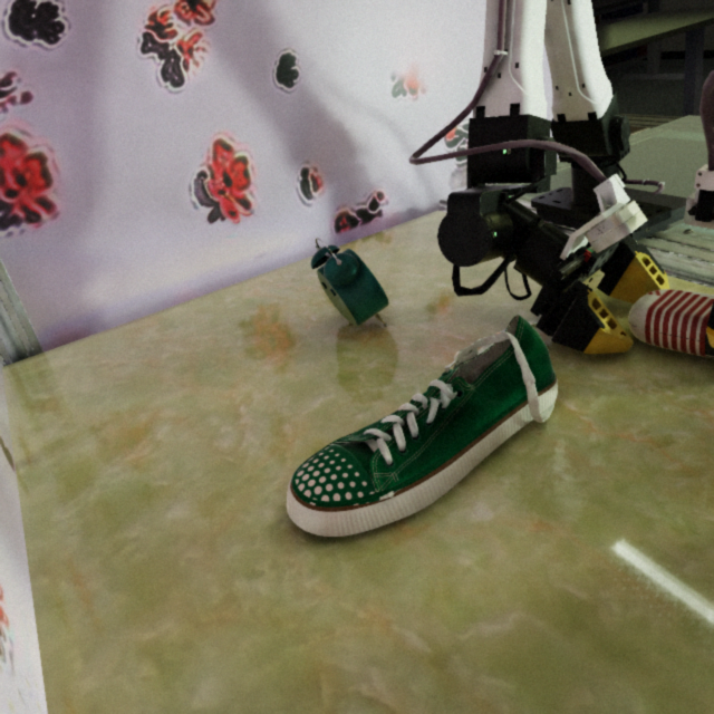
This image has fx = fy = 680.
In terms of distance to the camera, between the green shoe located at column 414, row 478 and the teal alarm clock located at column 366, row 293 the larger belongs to the teal alarm clock.
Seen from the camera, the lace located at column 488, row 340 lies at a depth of 0.573 meters.
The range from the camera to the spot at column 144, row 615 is 0.468 meters.
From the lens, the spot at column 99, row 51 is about 0.882 meters away.
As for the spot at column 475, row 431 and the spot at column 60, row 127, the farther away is the spot at column 60, row 127.
